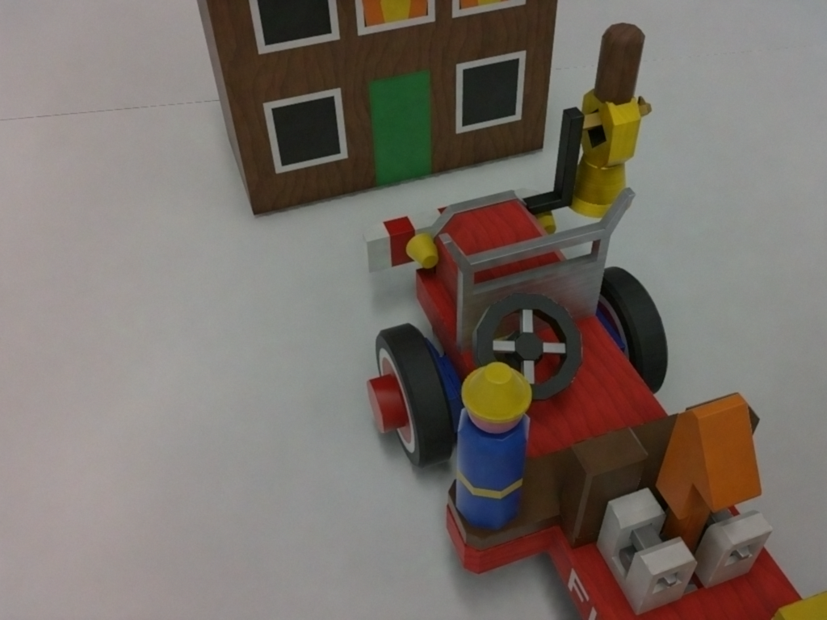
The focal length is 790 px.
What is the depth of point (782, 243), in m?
0.352
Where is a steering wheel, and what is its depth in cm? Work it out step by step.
Location: (513, 348)
Edge pixels: (482, 314), (576, 373)
Size in the image = sqrt((576 - 482)^2 + (373 - 314)^2) = 111 px
Actual size ≈ 3.0 cm
Distance from the camera = focal length * actual size / size in the image = 790 * 3.0 / 111 = 21.4 cm
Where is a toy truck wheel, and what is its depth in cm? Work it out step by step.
Location: (424, 380)
Edge pixels: (396, 326), (435, 464)
Size in the image = sqrt((435 - 396)^2 + (464 - 326)^2) = 143 px
Actual size ≈ 4.6 cm
Distance from the camera = focal length * actual size / size in the image = 790 * 4.6 / 143 = 25.4 cm
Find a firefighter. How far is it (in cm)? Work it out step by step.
Location: (477, 482)
Edge pixels: (457, 442), (526, 448)
Size in the image = sqrt((526 - 457)^2 + (448 - 442)^2) = 69 px
Actual size ≈ 1.6 cm
Distance from the camera = focal length * actual size / size in the image = 790 * 1.6 / 69 = 18.3 cm
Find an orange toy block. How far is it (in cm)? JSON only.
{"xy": [700, 462], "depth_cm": 16.4}
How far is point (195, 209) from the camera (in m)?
0.382
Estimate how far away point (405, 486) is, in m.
0.270
